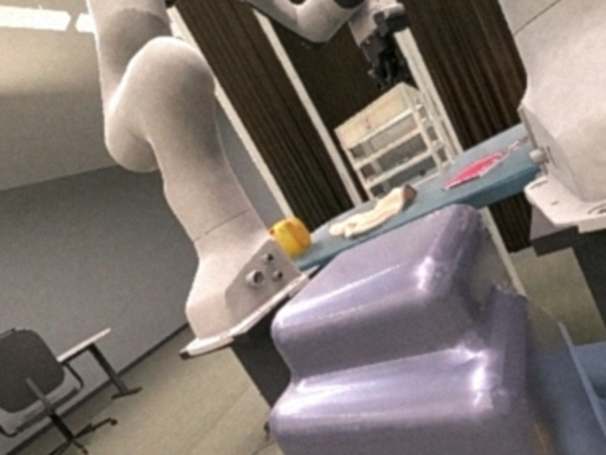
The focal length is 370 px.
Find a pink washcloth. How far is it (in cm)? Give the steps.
Location: (393, 200)
Endpoints: (335, 236), (416, 190)
Apparent size = √((416 - 335)² + (236 - 190)²) = 93 px
Actual size ≈ 20.4 cm
Distance from the camera = focal length × actual size / apparent size = 370 × 20.4 / 93 = 81.2 cm
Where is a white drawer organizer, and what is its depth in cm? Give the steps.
Location: (367, 124)
Endpoints: (352, 164), (437, 122)
Apparent size = √((437 - 352)² + (164 - 122)²) = 95 px
Actual size ≈ 25.2 cm
Distance from the camera = focal length × actual size / apparent size = 370 × 25.2 / 95 = 98.1 cm
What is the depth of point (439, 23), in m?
1.31
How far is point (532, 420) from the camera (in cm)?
24.6
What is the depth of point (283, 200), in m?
1.39
